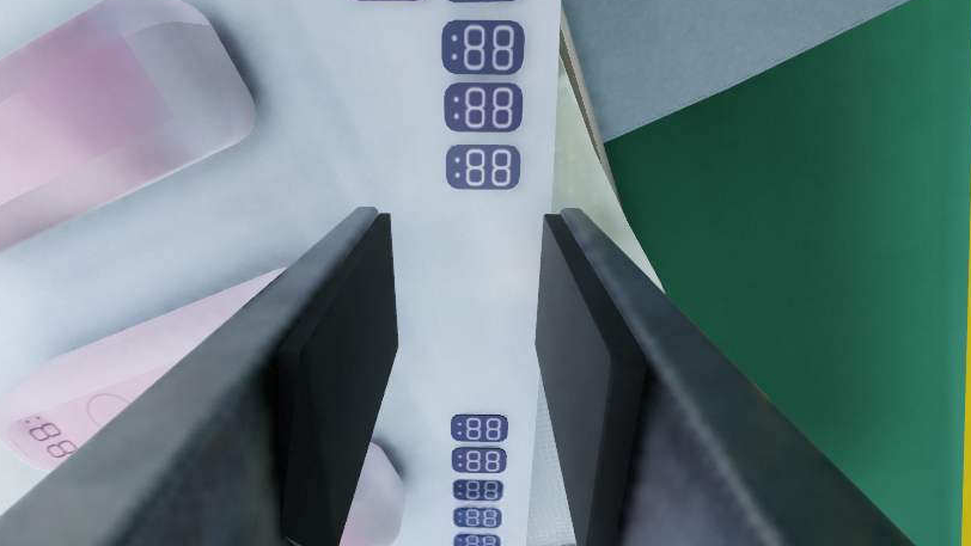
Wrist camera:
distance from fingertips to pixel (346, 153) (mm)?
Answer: 49
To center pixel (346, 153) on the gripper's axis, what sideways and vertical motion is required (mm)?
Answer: 30 left and 20 up
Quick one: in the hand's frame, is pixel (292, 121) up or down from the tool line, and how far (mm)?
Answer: 27 up
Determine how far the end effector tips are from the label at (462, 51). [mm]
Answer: 52
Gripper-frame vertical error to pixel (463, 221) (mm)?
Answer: 3 up
